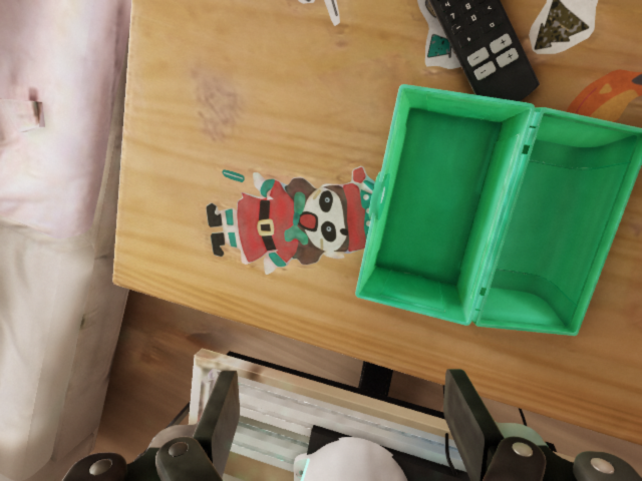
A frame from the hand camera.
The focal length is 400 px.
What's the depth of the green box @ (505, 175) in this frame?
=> 24.4 centimetres
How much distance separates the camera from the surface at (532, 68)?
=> 26.4 centimetres
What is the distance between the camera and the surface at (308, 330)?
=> 35.7 centimetres
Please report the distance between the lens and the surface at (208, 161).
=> 34.6 centimetres
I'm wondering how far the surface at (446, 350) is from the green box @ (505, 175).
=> 15.6 centimetres
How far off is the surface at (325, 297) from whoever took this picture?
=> 34.7 centimetres
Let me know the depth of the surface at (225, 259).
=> 36.2 centimetres
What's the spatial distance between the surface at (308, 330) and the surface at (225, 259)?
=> 9.8 centimetres
